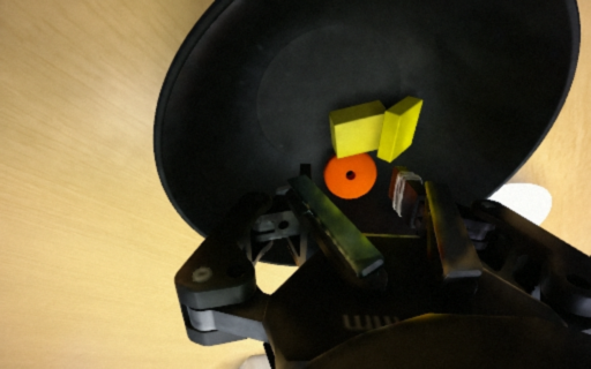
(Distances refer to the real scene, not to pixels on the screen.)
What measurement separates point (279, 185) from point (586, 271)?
0.15m

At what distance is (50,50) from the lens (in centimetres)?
12.5

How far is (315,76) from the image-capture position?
0.487 ft

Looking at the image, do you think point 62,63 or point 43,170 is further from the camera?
point 43,170

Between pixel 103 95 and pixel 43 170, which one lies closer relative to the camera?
pixel 103 95

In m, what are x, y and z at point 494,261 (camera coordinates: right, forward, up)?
(0.090, 0.119, -0.035)

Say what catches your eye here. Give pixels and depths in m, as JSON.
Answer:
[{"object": "orange disc", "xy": [354, 190], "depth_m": 0.189}, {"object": "yellow block", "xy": [360, 134], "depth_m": 0.163}]

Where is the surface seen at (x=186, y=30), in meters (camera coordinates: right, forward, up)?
(-0.052, 0.127, 0.074)

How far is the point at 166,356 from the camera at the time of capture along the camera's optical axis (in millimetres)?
534

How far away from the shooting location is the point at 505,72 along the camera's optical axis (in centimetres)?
12.0

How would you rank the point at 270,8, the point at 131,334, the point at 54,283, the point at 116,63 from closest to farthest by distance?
the point at 270,8, the point at 116,63, the point at 54,283, the point at 131,334

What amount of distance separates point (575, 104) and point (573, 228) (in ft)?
0.88

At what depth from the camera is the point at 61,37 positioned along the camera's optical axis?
0.400ft

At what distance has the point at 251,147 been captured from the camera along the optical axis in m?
0.17

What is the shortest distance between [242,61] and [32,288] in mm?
334

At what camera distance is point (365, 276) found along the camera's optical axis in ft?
0.24

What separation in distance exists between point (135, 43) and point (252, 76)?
57mm

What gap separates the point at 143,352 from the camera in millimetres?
490
